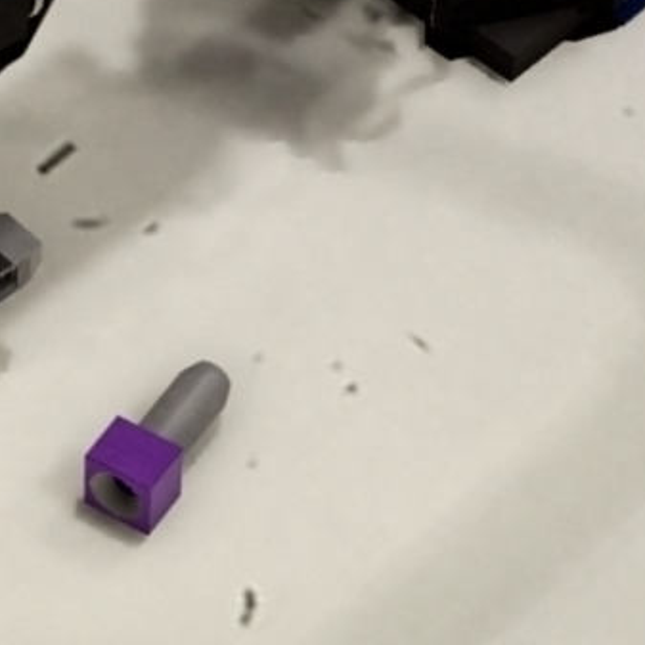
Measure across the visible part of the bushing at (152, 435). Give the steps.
Physical size ~ 4.5 cm
Edges: (111, 516), (189, 365)
Size in pixels = sqrt((189 - 111)**2 + (516 - 365)**2) = 170 px
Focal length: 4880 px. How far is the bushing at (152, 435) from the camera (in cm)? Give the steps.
Distance from the camera = focal length * physical size / size in pixels = 4880 * 4.5 / 170 = 129.2 cm
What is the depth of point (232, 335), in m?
1.29
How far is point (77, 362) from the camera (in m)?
1.28
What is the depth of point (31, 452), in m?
1.26
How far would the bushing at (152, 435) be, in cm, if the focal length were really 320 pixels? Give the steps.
Distance from the camera = focal length * physical size / size in pixels = 320 * 4.5 / 170 = 8.5 cm
